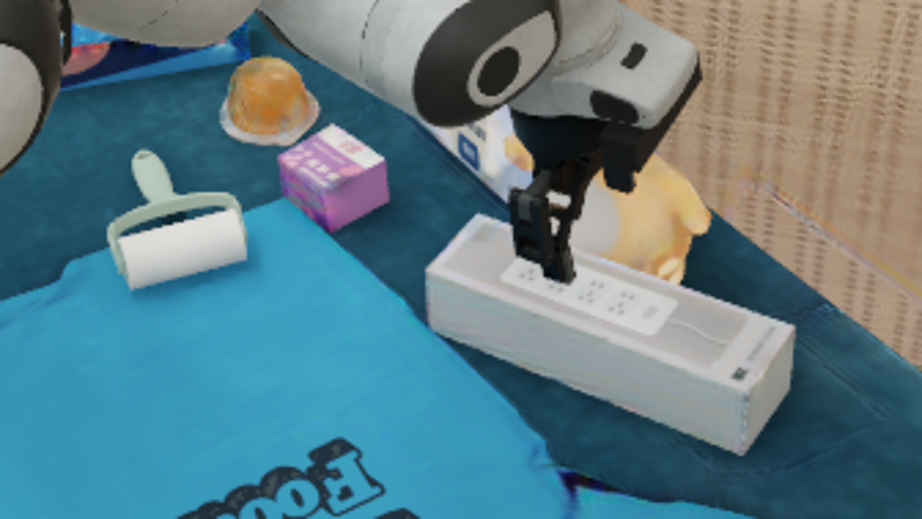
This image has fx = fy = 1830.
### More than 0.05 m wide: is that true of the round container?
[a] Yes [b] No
[a] Yes

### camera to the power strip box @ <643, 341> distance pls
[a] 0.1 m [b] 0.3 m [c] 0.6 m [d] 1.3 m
[d] 1.3 m

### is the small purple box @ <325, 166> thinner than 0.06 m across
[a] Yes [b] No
[b] No

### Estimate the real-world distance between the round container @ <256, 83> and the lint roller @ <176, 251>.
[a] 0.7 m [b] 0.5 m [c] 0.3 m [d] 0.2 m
[d] 0.2 m

